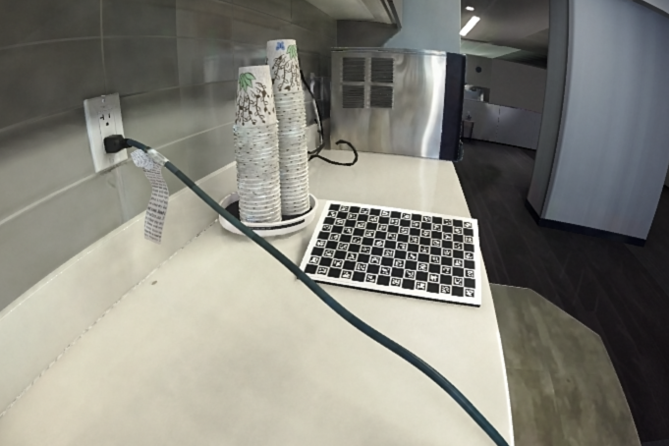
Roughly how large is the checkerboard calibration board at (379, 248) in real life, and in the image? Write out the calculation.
Actual size ≈ 29.8 cm
Endpoints: (311, 239), (480, 263)
Size in pixels = √((480 - 311)² + (263 - 239)²) = 171 px
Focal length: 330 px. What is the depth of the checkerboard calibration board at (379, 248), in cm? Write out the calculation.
Depth = focal length · actual size / size in pixels = 330 · 29.8 / 171 = 57.5 cm
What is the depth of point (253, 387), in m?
0.350
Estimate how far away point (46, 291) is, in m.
0.340
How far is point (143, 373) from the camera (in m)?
0.354
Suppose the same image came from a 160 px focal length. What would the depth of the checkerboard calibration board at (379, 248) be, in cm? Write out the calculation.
Depth = focal length · actual size / size in pixels = 160 · 29.8 / 171 = 27.9 cm
